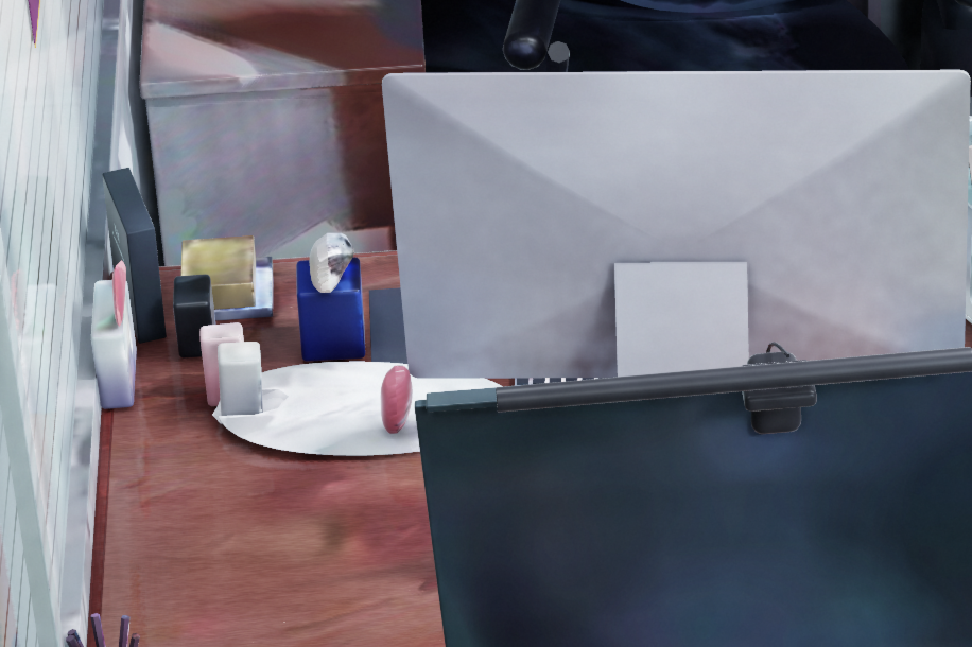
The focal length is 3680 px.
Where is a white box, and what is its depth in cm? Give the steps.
Pixel: (236, 367)
Edges: (238, 342), (242, 414)
Apparent size = sqrt((242 - 238)^2 + (414 - 342)^2) = 72 px
Physical size: about 9.0 cm
Depth = focal length * physical size / apparent size = 3680 * 9.0 / 72 = 460.0 cm
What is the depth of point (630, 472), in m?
3.64
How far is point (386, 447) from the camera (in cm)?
434.9
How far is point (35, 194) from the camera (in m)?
4.10
